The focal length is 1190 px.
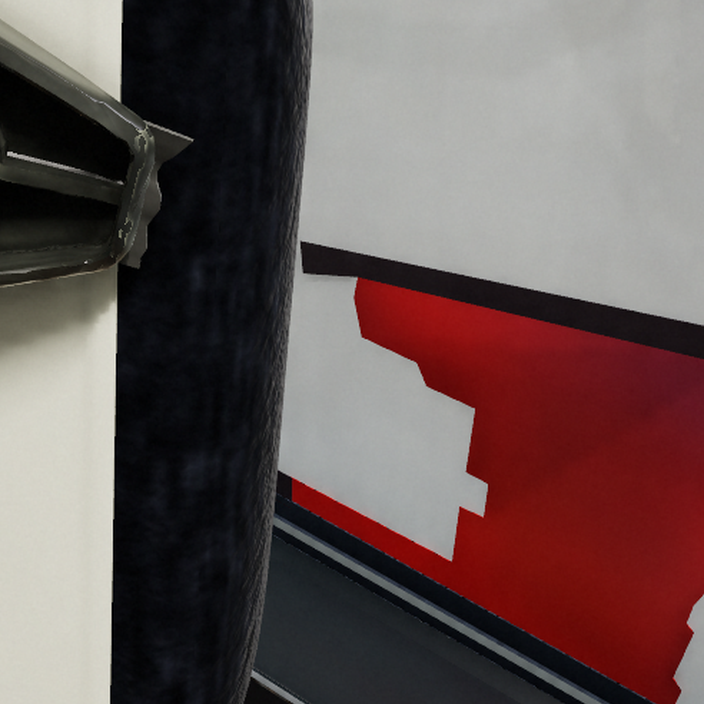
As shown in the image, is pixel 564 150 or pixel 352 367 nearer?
pixel 564 150

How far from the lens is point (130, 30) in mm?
101

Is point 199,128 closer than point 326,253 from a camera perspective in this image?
Yes

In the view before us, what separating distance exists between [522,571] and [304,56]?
19.8cm

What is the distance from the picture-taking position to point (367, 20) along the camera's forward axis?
0.784 feet

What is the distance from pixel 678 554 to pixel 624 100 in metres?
0.101

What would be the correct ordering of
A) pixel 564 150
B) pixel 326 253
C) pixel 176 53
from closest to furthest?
pixel 176 53 < pixel 564 150 < pixel 326 253

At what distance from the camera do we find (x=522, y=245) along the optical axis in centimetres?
24.3

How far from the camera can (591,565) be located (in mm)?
275

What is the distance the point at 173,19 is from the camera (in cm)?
10.0

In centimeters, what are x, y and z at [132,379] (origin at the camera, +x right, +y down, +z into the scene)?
(-2.1, 0.3, 11.5)

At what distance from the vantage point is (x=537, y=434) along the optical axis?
0.870 ft

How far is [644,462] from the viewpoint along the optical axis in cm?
25.1

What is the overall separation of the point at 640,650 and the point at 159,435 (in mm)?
192

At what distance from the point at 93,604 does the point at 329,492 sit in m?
0.197

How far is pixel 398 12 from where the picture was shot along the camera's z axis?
23.3 centimetres

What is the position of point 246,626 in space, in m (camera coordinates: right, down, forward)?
(-0.012, 0.031, 0.138)

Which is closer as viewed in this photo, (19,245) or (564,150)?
(19,245)

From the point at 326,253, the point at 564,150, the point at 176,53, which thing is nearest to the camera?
the point at 176,53

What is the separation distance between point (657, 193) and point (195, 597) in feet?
0.426

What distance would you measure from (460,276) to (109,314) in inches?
6.00

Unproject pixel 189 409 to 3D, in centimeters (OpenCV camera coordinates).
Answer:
(-1.6, 0.6, 11.7)

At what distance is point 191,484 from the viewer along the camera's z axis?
12.1 cm
